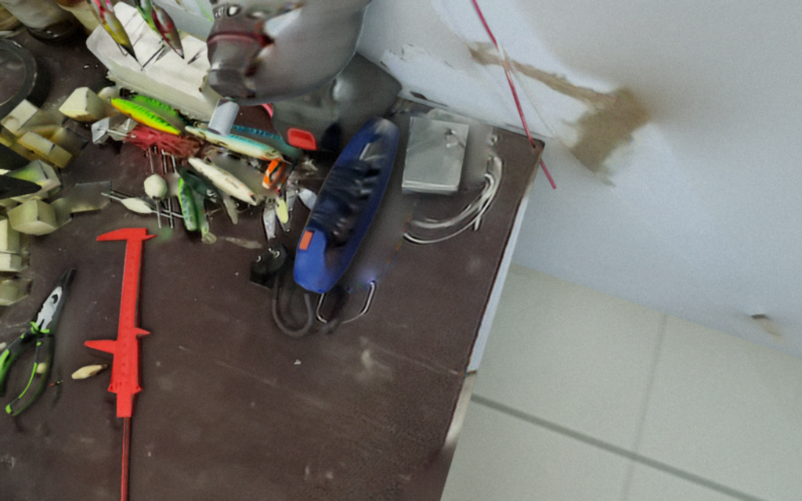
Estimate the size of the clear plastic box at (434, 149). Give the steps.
Physical size ~ 8.7 cm
Endpoints: (429, 193), (439, 120)
Size in pixels = sqrt((439 - 429)**2 + (193 - 120)**2) = 74 px
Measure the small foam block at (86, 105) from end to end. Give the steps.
Physical size ~ 4.2 cm
Endpoints: (74, 121), (96, 94)
Size in pixels = sqrt((96 - 74)**2 + (121 - 94)**2) = 35 px
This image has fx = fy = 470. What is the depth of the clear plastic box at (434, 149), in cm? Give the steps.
Depth = focal length * physical size / size in pixels = 470 * 8.7 / 74 = 55.3 cm
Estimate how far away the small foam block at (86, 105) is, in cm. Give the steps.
Depth = focal length * physical size / size in pixels = 470 * 4.2 / 35 = 56.4 cm
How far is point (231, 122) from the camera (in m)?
0.361
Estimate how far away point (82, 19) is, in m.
0.570
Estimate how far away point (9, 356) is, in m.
0.506
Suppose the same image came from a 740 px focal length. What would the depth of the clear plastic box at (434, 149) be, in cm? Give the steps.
Depth = focal length * physical size / size in pixels = 740 * 8.7 / 74 = 87.0 cm
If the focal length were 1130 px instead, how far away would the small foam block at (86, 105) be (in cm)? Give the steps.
Depth = focal length * physical size / size in pixels = 1130 * 4.2 / 35 = 135.6 cm
